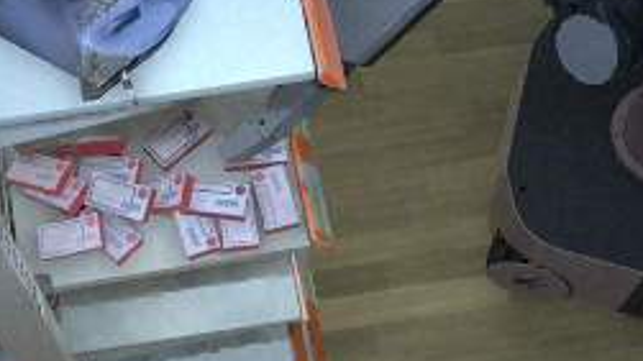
the spot at column 144, row 334 camera depth (feet) ... 5.2
direct distance the spot at column 203, row 346–the spot at column 546, row 44 (feet) ... 2.7
the spot at column 493, row 221 depth (feet) ... 7.5
the spot at column 139, row 334 camera depth (feet) ... 5.2
the spot at column 42, row 190 depth (feet) ... 4.3
distance the spot at column 144, row 334 to the spot at column 42, row 190 (feet) ... 1.1
the spot at column 577, row 154 range from camera (feet) ... 7.1
